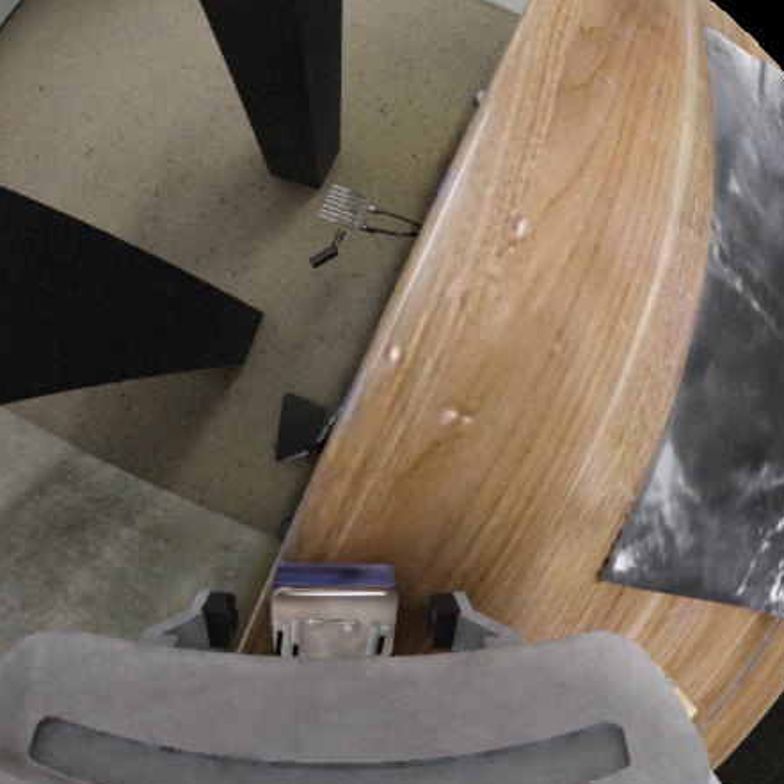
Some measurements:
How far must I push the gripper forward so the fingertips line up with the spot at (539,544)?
0.7 inches
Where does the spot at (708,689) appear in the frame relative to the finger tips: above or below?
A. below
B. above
A. below
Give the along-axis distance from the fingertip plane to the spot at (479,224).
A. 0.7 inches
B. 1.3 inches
A. 0.7 inches
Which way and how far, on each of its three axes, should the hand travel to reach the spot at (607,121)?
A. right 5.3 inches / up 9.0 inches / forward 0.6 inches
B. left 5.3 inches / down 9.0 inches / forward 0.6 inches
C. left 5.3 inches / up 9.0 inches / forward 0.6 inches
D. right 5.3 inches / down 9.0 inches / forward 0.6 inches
A. right 5.3 inches / up 9.0 inches / forward 0.6 inches
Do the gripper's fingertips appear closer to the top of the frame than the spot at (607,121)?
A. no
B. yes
A. no
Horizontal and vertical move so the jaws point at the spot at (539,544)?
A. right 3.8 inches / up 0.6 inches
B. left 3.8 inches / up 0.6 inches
A. right 3.8 inches / up 0.6 inches
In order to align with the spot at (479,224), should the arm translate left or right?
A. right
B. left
A. right
